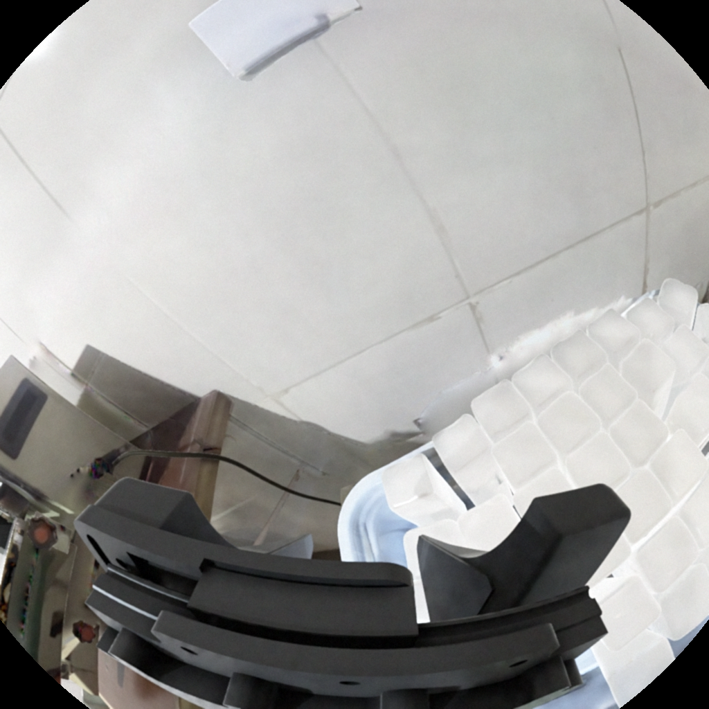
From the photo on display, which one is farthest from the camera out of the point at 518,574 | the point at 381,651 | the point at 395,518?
the point at 395,518

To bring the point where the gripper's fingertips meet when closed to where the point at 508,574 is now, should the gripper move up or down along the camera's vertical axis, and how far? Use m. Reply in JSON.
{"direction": "up", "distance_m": 0.050}

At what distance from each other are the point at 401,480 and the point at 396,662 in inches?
8.60

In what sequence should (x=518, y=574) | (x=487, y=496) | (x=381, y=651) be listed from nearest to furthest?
(x=381, y=651)
(x=518, y=574)
(x=487, y=496)

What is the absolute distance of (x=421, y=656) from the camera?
20mm

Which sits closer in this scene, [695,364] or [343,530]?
[695,364]

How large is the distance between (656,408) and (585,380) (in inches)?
2.99

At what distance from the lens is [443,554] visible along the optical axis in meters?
0.09

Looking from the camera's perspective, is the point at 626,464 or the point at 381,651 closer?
the point at 381,651

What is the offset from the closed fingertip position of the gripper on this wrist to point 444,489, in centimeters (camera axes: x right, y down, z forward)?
(7.1, 1.8, 9.7)

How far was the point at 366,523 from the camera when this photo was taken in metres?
0.28

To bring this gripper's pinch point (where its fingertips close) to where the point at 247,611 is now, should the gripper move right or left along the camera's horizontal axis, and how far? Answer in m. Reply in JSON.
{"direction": "left", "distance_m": 0.018}

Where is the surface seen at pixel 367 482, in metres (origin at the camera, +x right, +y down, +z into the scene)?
(0.013, 0.129, 0.289)

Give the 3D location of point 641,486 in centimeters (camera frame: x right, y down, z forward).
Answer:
(18.6, 8.5, 12.1)

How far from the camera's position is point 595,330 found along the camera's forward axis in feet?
0.66

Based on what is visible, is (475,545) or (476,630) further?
(475,545)

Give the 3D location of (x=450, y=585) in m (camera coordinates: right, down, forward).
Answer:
(0.032, 0.077, 0.078)

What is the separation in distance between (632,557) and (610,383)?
0.13 meters

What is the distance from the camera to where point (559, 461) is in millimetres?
184

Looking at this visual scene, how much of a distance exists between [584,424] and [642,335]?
0.335ft

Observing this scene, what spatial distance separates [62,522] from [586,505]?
0.60 m

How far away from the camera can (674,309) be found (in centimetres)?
16.1

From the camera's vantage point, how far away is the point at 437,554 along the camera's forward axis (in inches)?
3.79

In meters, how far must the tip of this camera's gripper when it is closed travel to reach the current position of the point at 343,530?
0.15

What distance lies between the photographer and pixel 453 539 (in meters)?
0.18

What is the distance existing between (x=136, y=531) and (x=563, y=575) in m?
0.08

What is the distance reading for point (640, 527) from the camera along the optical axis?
10.6 cm
